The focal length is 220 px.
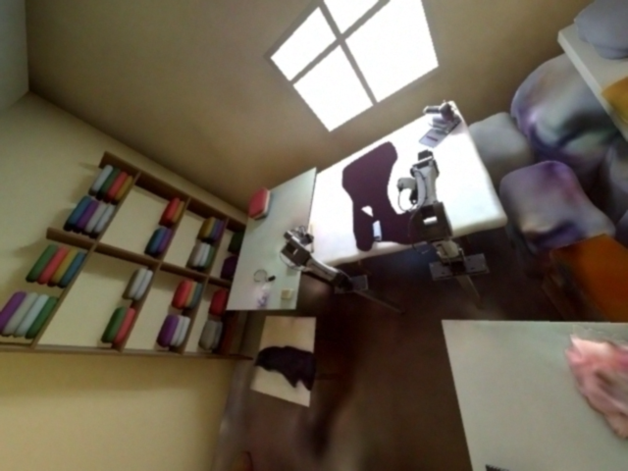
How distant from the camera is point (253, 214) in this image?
2.189 metres

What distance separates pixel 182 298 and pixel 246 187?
1.516 metres

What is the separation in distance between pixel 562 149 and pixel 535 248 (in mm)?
553

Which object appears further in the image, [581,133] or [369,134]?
[369,134]

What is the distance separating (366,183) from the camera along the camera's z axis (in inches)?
60.26

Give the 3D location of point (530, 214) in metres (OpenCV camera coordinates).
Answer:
(1.065, -0.104, 1.067)

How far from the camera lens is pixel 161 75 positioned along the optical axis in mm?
1697

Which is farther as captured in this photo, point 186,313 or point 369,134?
point 186,313

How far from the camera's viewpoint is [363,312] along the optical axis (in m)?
2.058

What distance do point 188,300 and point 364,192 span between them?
212.7cm

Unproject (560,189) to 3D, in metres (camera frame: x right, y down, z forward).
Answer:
(1.185, -0.219, 1.040)

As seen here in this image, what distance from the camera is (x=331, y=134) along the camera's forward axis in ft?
6.494

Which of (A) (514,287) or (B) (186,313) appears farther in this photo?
(B) (186,313)

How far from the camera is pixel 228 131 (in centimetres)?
210.8

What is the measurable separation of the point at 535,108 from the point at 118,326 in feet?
10.937

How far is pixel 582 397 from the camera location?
26.36 inches

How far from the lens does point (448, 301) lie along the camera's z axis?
1.662m
